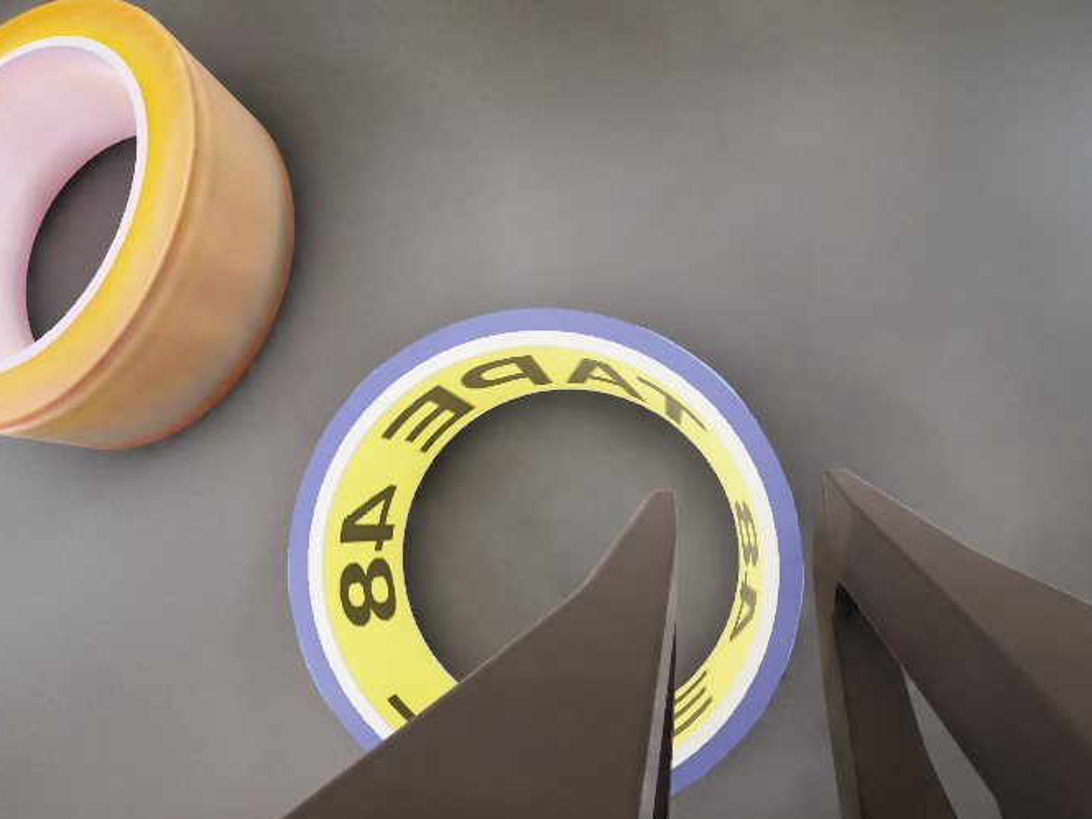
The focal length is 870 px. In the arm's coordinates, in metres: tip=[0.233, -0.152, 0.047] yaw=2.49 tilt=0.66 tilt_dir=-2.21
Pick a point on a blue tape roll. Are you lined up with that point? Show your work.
Blue tape roll: at (362, 597)
Spot straight below the gripper: (711, 522)
Offset right in the image ≈ -0.069 m
Offset up in the image ≈ -0.016 m
Image right, in the arm's axes = (cos(yaw), sin(yaw)) = (cos(2.49), sin(2.49)) = (-0.795, 0.606)
Image up, in the arm's axes = (-sin(yaw), cos(yaw)) = (-0.606, -0.795)
Move = offset right × image right + offset up × image up = -0.069 × (-0.795, 0.606) + (-0.016) × (-0.606, -0.795) = (0.065, -0.029) m
Target = tip + move = (0.233, -0.152) + (0.065, -0.029) = (0.298, -0.181) m
Distance to move = √(0.065² + (-0.029)²) = 0.071 m
Lined up (within 0.02 m)? 0.071 ≥ 0.02, so no
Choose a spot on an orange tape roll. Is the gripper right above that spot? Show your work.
Orange tape roll: at (193, 224)
Spot straight below the gripper: (711, 522)
Offset right in the image ≈ -0.102 m
Offset up in the image ≈ 0.055 m
Image right, in the arm's axes = (cos(yaw), sin(yaw)) = (cos(2.49), sin(2.49)) = (-0.795, 0.606)
Image up, in the arm's axes = (-sin(yaw), cos(yaw)) = (-0.606, -0.795)
Move = offset right × image right + offset up × image up = -0.102 × (-0.795, 0.606) + 0.055 × (-0.606, -0.795) = (0.048, -0.106) m
Target = tip + move = (0.233, -0.152) + (0.048, -0.106) = (0.281, -0.258) m
Distance to move = √(0.048² + (-0.106)²) = 0.116 m
Lined up (within 0.02 m)? 0.116 ≥ 0.02, so no
